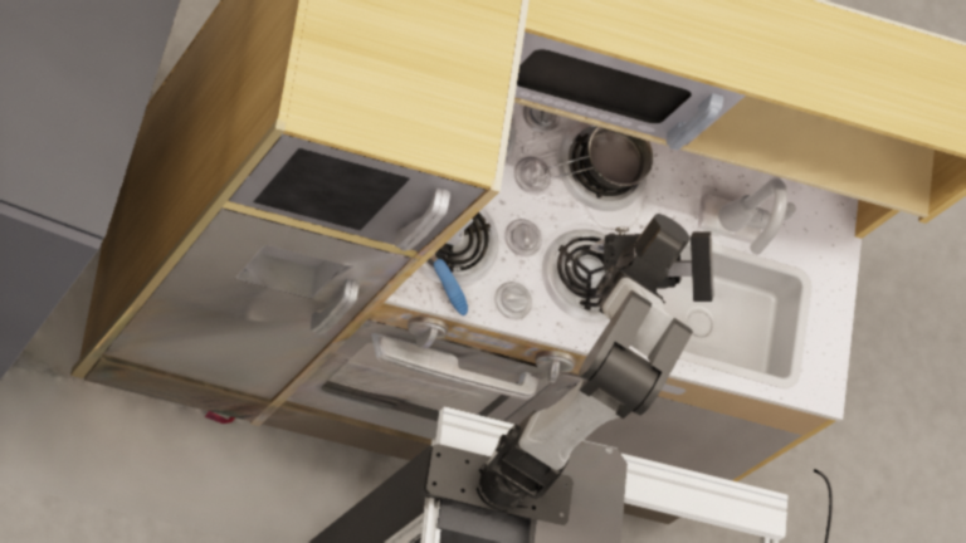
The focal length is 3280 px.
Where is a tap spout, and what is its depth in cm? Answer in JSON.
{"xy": [754, 201], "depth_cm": 457.7}
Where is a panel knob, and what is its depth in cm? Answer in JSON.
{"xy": [421, 333], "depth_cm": 452.2}
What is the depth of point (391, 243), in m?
4.270
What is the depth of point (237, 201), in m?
4.212
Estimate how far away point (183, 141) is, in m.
4.561
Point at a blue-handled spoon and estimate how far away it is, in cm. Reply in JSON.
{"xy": [452, 288], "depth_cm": 446.8}
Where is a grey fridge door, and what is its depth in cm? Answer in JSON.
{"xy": [267, 303], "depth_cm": 453.6}
